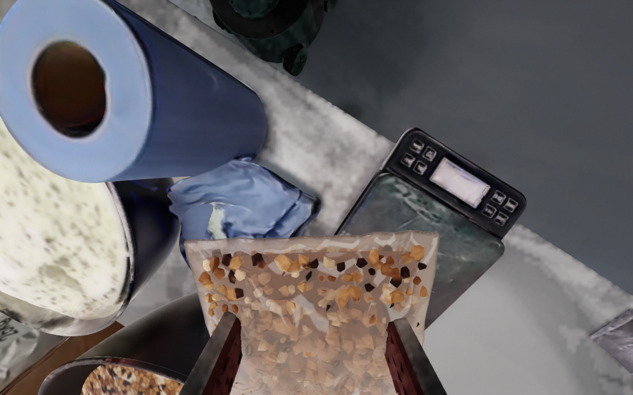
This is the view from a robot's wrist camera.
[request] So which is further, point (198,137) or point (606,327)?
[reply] Point (606,327).
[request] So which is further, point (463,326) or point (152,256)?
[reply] Point (463,326).
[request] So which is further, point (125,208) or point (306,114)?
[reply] Point (306,114).
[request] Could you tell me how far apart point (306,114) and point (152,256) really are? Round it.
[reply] Approx. 28 cm.
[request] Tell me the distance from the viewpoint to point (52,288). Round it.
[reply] Approx. 22 cm.
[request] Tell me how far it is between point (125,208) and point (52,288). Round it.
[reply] Approx. 15 cm.
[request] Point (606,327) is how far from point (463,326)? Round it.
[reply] Approx. 19 cm.
